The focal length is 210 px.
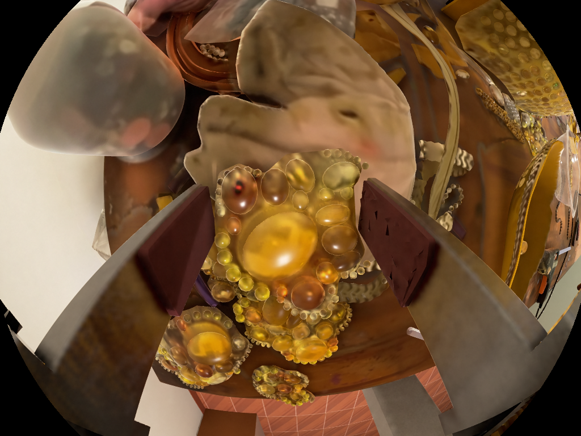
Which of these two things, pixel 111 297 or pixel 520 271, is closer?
pixel 111 297

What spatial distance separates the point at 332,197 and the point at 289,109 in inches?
2.17

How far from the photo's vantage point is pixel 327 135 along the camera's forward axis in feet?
0.292

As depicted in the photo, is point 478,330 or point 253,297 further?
point 253,297

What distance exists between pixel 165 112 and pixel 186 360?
0.162 m

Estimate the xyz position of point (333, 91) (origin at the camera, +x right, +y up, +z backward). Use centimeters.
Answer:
(2.2, 6.4, -9.1)

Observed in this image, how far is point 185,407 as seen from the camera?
0.901 metres

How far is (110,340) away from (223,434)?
1899mm

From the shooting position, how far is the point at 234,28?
0.088m

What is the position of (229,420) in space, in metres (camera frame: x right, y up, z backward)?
(-0.486, -1.613, -1.051)

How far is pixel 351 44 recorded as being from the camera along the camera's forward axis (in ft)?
0.258

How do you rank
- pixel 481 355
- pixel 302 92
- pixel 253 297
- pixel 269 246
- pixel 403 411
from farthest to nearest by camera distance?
pixel 403 411
pixel 253 297
pixel 302 92
pixel 269 246
pixel 481 355

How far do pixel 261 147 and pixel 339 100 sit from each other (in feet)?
0.145

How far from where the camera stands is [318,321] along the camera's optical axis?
13.0 cm

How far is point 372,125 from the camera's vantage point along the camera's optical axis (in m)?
0.083

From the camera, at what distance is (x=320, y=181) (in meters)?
0.079

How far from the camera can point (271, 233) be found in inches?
2.85
